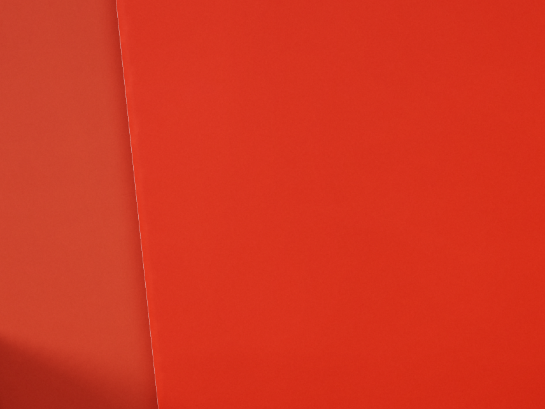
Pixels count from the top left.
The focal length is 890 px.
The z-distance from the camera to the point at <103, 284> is 7.4 cm.
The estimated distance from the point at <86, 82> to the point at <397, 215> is 2.6 cm.
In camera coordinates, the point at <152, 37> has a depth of 6.5 cm.
